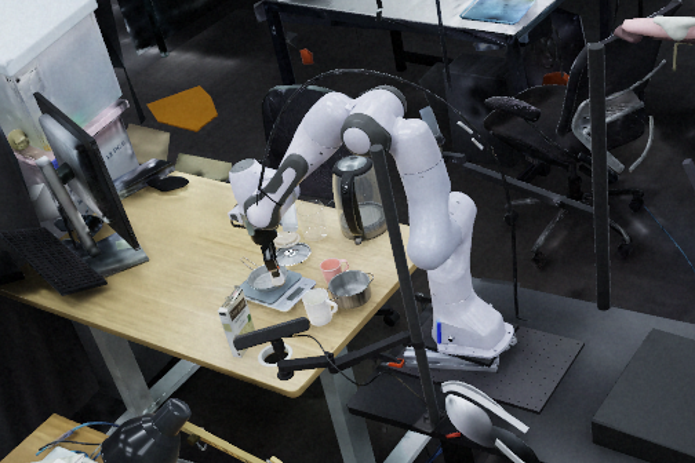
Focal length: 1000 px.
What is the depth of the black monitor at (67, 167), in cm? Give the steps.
Real size ≈ 61.2 cm
Opposite edges: (34, 92), (115, 274)
Size in pixels = √((115 − 34)² + (274 − 92)²) = 199 px
Distance from the camera = focal length × real size ÷ size in pixels = 1000 × 61.2 ÷ 199 = 307.5 cm
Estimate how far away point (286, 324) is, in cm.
223.2
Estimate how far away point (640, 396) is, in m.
2.38
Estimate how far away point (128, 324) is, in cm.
290.6
